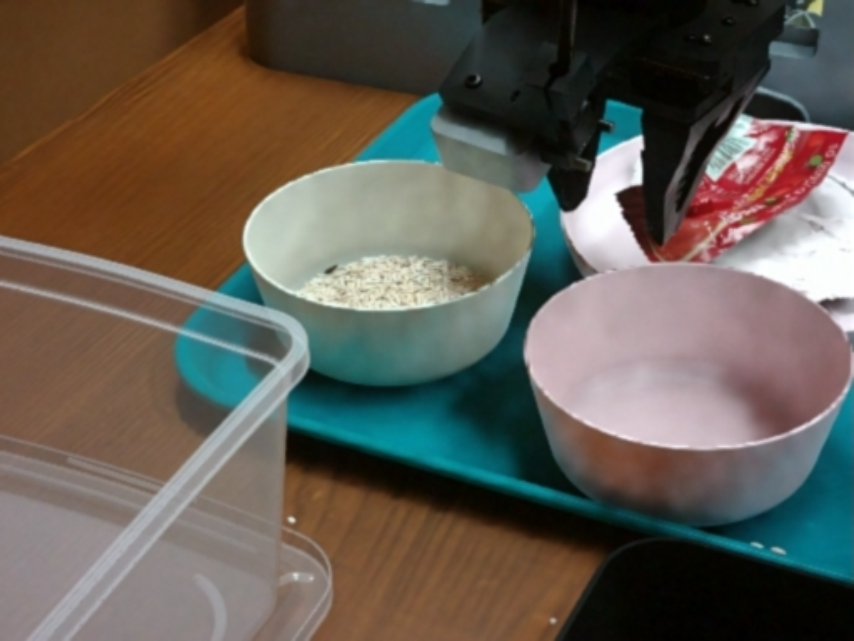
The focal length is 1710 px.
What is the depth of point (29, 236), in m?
0.806
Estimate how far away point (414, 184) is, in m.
0.749
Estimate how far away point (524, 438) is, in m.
0.660
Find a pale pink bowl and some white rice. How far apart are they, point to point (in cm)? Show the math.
Pale pink bowl: at (696, 428), depth ~ 65.8 cm
White rice: at (314, 287), depth ~ 73.4 cm
Difference in the image plane ~ 16.2 cm
Depth difference = 73.4 - 65.8 = 7.6 cm
Total distance = sqrt(difference in the image plane**2 + depth difference**2) = sqrt(16.2**2 + 7.6**2) = 17.9 cm
